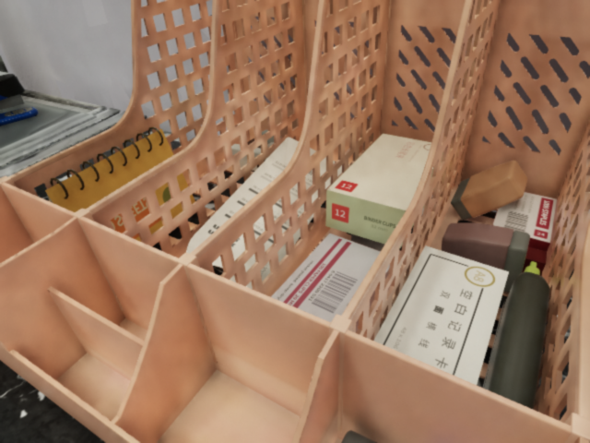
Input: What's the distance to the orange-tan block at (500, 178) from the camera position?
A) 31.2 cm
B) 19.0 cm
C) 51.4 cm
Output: A
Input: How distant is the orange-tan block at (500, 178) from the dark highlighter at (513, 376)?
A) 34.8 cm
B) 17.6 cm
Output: B
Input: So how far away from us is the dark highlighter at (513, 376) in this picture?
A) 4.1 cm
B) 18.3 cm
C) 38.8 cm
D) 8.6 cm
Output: B
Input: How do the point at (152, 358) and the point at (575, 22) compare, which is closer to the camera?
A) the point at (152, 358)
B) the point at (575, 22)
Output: A
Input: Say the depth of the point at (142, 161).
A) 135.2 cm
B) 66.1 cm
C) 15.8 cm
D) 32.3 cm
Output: D
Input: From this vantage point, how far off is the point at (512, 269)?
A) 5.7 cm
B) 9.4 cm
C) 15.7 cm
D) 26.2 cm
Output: D
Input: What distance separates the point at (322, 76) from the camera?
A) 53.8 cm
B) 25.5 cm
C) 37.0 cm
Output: B
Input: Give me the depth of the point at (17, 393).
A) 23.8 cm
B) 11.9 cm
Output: A
